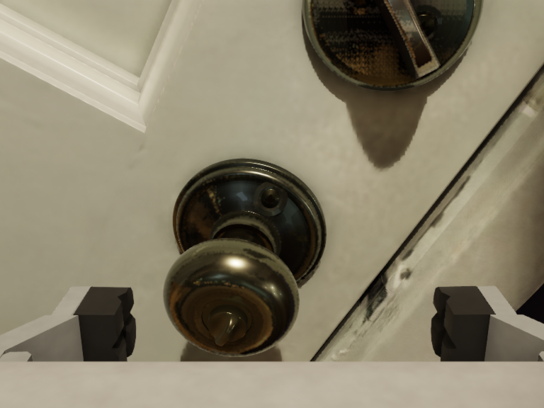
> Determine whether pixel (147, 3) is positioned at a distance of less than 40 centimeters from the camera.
yes
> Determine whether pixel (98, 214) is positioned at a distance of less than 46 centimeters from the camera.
yes
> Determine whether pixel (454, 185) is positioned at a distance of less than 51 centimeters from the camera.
yes
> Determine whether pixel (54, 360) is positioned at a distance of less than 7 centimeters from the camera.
no
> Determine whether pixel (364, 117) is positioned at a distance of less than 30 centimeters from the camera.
yes
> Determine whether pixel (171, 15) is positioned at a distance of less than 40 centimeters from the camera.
yes
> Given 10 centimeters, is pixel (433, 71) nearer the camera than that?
no
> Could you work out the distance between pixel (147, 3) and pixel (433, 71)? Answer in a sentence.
A string stretched from pixel (147, 3) to pixel (433, 71) would measure 11.7 centimeters.
